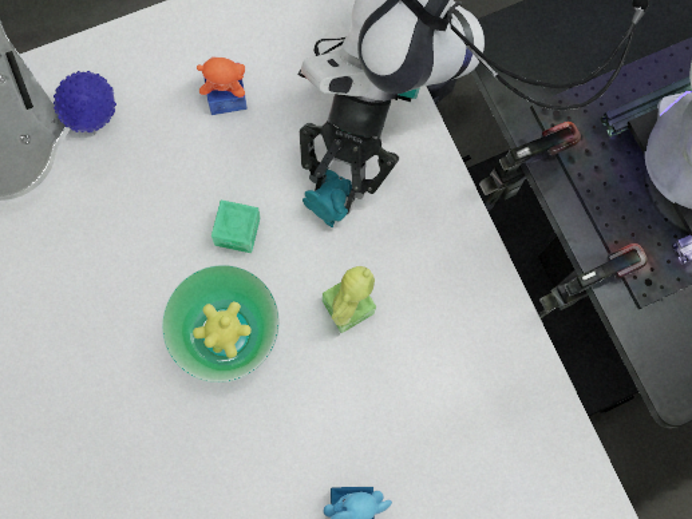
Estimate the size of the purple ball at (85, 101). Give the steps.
Physical span ≈ 8.3 cm
Endpoints: (53, 101), (115, 101)
Span in pixels = 115 - 53 = 62 px
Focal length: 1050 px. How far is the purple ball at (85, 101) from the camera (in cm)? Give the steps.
Depth = focal length * physical span / span in pixels = 1050 * 8.3 / 62 = 140.6 cm
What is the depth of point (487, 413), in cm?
141.3
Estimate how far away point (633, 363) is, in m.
1.340
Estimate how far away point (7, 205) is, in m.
1.479
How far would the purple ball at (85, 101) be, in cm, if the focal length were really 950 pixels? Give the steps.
Depth = focal length * physical span / span in pixels = 950 * 8.3 / 62 = 127.2 cm
